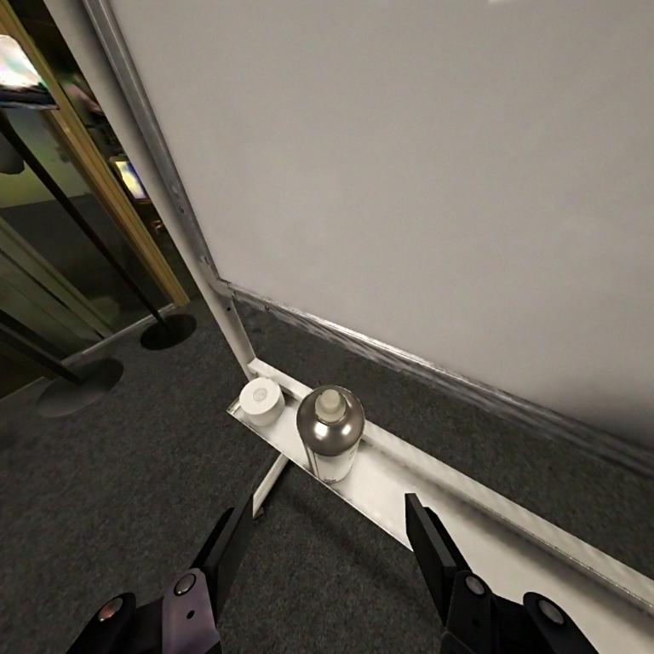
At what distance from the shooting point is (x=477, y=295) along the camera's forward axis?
9.7 cm

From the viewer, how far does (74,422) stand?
38.12 inches

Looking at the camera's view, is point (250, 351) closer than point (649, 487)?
Yes

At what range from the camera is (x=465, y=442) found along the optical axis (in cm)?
89.0

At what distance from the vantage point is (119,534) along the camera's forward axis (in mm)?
696

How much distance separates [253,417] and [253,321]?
1.267 m

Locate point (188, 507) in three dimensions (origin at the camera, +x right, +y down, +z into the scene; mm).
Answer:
(-516, 675, 743)

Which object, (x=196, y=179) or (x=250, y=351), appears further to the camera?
(x=250, y=351)

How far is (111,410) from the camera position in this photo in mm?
1011

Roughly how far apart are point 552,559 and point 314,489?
2.425ft

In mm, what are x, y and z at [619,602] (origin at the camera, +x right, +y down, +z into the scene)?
(289, 272, 197)

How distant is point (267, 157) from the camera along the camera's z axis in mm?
111

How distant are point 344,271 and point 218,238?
0.417 feet

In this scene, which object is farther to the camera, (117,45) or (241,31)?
(117,45)

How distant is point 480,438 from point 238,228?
1215 millimetres

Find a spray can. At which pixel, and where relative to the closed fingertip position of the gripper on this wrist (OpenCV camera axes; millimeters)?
(325,434), offset (-2, -15, 42)

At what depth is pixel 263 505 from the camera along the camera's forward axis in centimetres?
74.6

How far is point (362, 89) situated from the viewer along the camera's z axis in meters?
0.077

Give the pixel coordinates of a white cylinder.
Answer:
(262, 410)
